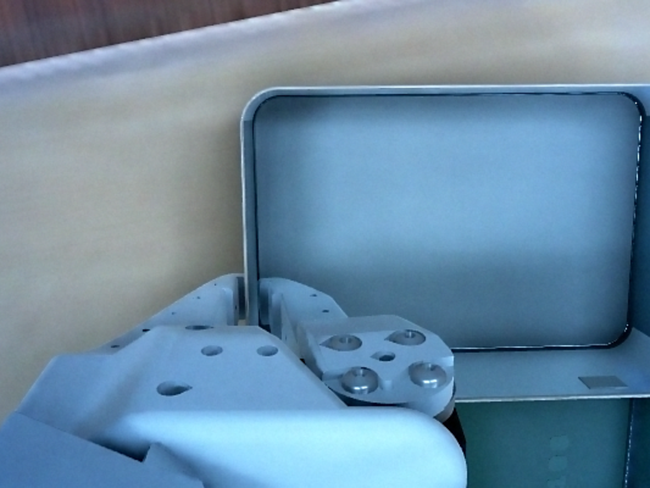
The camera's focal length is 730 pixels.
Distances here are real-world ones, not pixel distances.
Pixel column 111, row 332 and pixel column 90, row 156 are 0.05 m apart.
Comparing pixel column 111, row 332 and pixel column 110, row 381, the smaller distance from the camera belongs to pixel column 110, row 381.
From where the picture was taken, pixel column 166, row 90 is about 0.21 m away.
